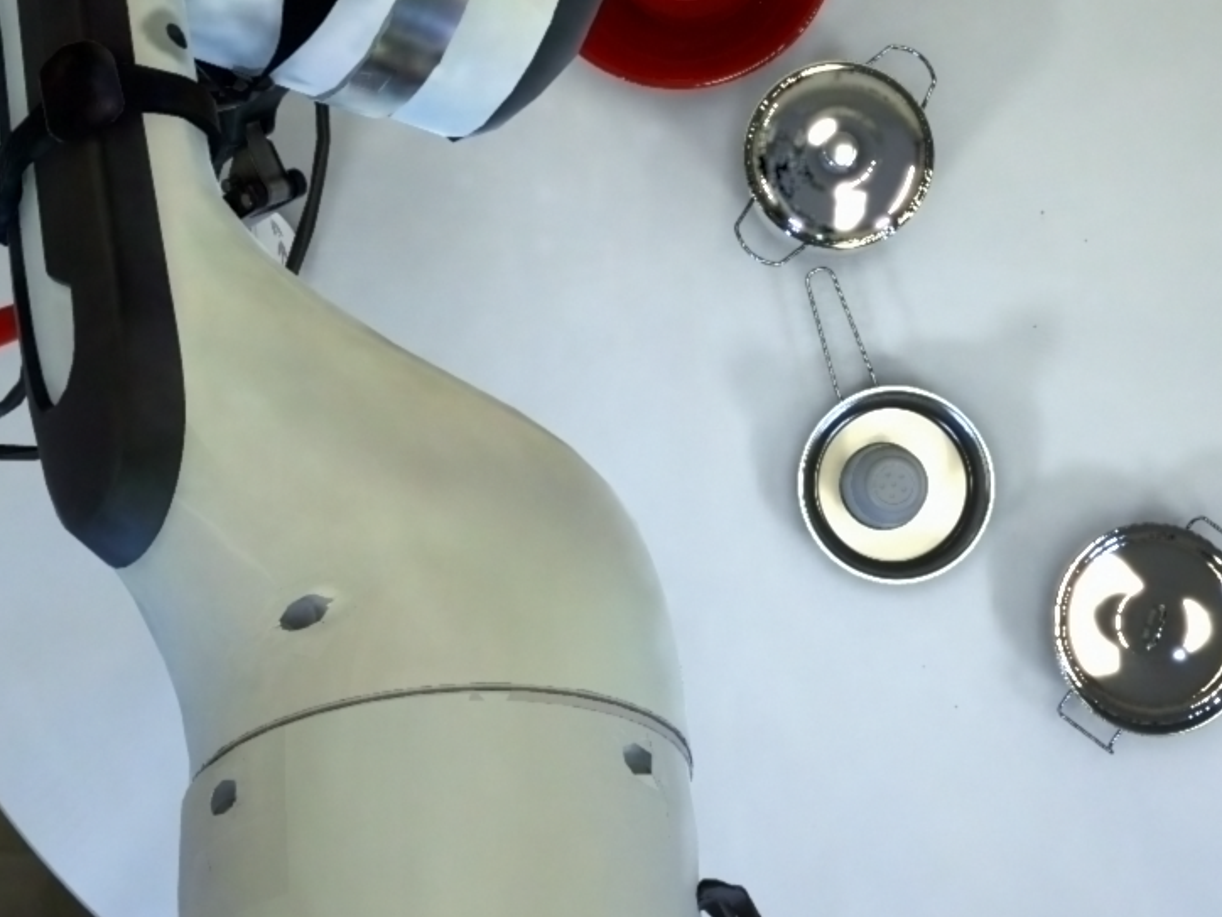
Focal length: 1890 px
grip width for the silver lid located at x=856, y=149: 9 centimeters
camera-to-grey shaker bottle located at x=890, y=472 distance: 92 centimeters
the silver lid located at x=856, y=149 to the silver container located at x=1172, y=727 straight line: 32 centimeters
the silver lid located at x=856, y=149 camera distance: 93 centimeters
